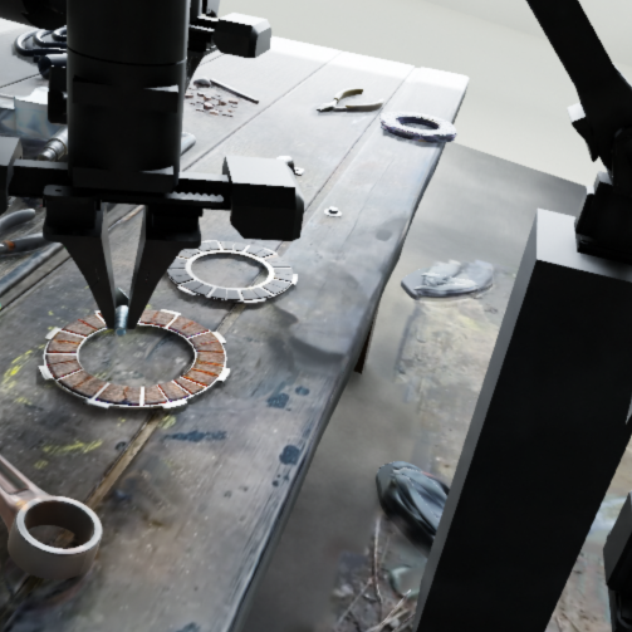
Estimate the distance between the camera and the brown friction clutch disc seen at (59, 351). 0.476 m
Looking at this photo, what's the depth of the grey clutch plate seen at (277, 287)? 0.585 m
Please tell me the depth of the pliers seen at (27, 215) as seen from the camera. 0.613 m
